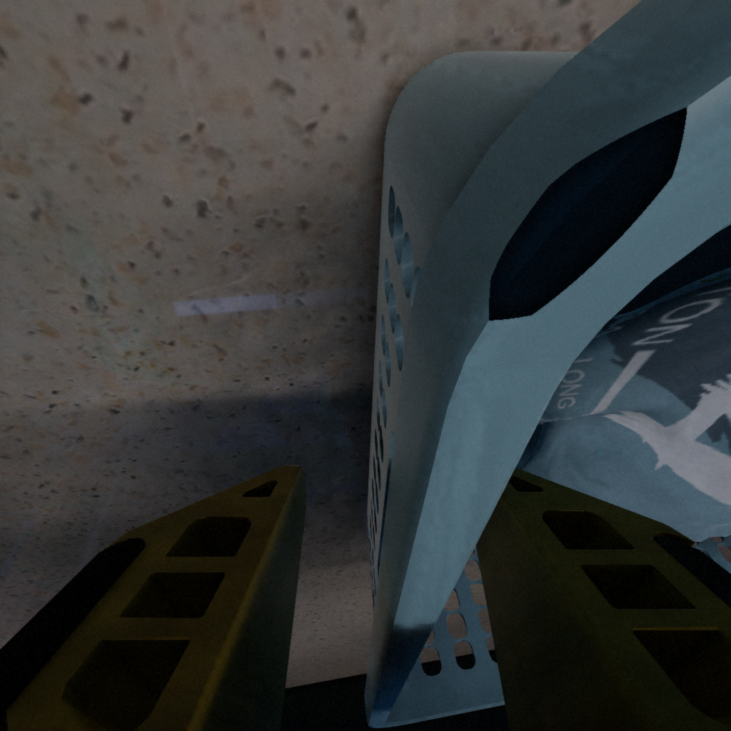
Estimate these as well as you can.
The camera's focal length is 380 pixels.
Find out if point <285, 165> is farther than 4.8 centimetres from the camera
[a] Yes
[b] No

[a] Yes

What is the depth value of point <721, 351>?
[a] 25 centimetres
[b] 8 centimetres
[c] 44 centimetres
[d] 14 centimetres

[b] 8 centimetres

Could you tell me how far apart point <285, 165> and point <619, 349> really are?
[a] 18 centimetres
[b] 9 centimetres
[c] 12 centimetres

[b] 9 centimetres

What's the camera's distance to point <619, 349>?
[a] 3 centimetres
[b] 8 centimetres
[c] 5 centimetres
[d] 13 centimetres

[b] 8 centimetres

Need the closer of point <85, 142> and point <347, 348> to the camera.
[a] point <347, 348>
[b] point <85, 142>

[b] point <85, 142>

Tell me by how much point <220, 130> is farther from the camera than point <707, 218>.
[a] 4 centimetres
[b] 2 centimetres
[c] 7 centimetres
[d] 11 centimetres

[c] 7 centimetres

